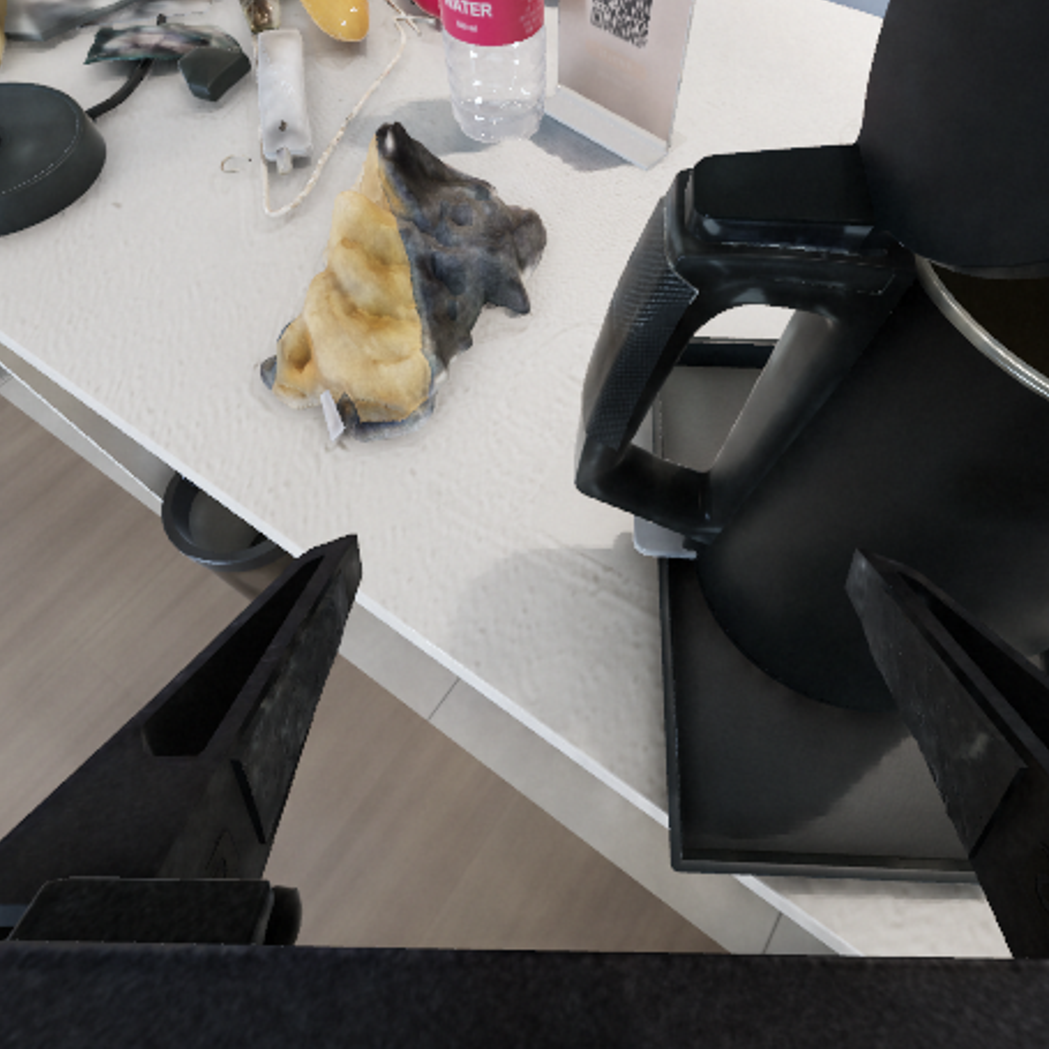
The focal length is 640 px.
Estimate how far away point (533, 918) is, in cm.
92.8
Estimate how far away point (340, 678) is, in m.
1.086
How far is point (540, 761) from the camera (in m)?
1.028
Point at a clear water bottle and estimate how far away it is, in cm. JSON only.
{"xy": [494, 109], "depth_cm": 40.2}
